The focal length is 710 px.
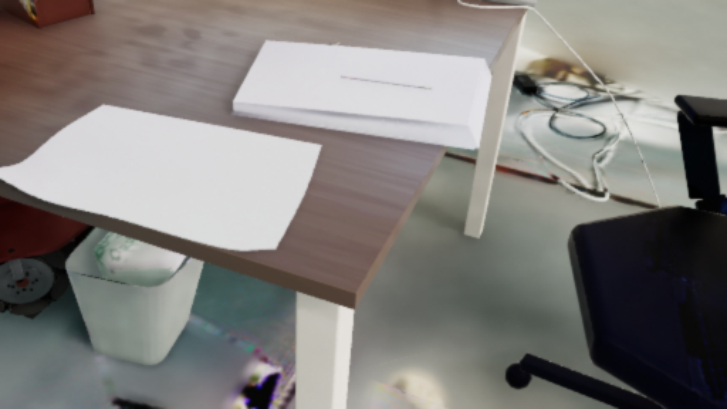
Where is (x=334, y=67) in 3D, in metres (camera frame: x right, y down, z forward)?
(-0.042, -0.196, 1.014)

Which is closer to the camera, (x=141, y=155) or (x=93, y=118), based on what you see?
(x=141, y=155)

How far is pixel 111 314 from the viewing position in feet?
4.73

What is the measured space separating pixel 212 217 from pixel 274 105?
22.7 cm

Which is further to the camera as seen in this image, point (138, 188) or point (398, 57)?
point (398, 57)

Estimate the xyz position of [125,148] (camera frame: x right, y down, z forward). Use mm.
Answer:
(-281, -66, 836)

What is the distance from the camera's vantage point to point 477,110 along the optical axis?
3.098 feet

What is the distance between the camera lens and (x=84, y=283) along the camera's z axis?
4.574 feet

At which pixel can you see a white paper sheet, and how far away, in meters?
(237, 182), 0.795 meters

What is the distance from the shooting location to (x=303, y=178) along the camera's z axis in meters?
0.81

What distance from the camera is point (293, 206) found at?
2.509 feet

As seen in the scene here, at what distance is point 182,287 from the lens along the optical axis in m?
1.47

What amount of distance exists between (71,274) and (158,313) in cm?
18.3

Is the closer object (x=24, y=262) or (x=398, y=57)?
(x=398, y=57)

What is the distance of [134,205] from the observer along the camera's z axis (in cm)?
74.6

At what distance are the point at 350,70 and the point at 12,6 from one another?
56.6cm

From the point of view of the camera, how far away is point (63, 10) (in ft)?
3.69

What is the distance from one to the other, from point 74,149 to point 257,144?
0.695 ft
